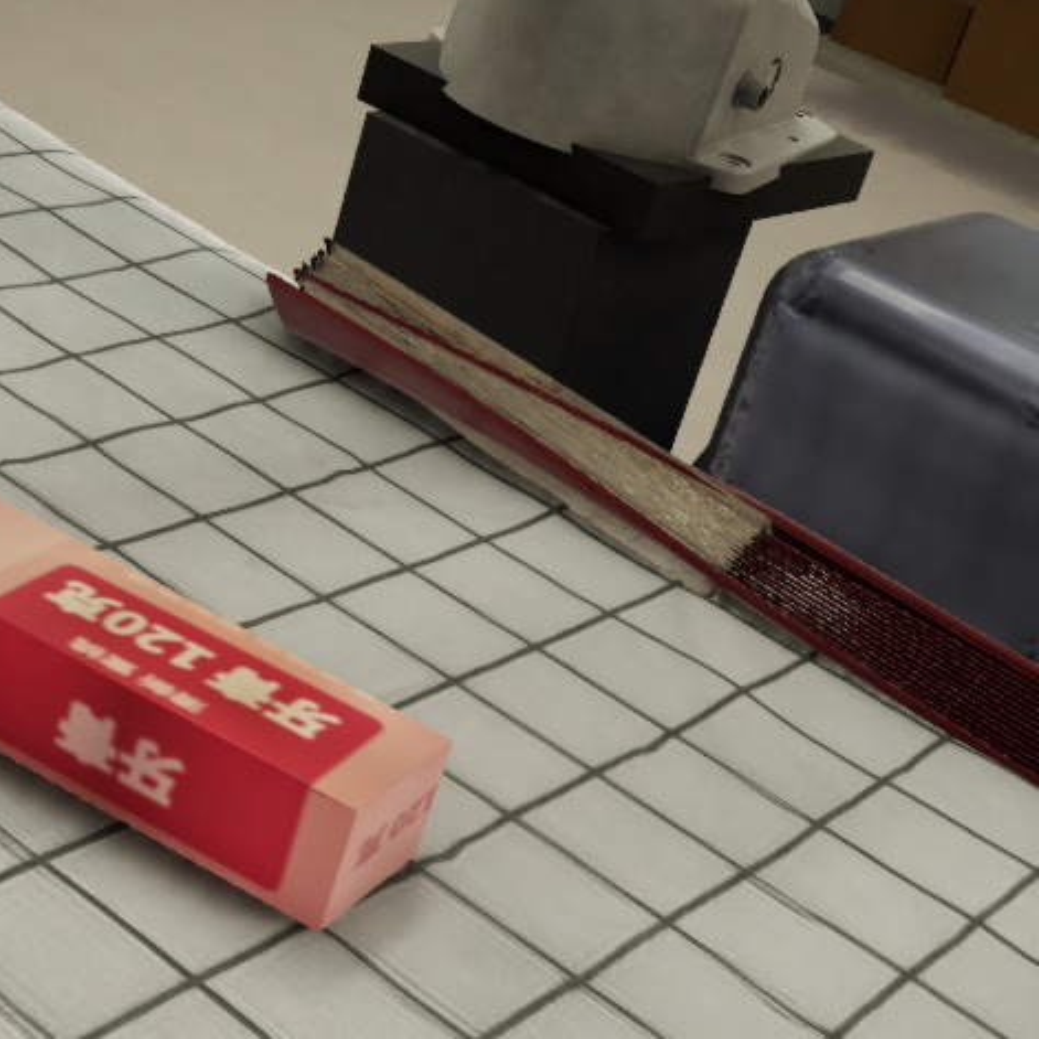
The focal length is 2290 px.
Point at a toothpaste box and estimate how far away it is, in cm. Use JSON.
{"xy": [54, 671], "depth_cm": 51.9}
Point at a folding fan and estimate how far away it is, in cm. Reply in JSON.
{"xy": [406, 327], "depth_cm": 76.7}
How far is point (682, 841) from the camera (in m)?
0.577
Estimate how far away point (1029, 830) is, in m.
0.623
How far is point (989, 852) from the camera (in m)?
0.609
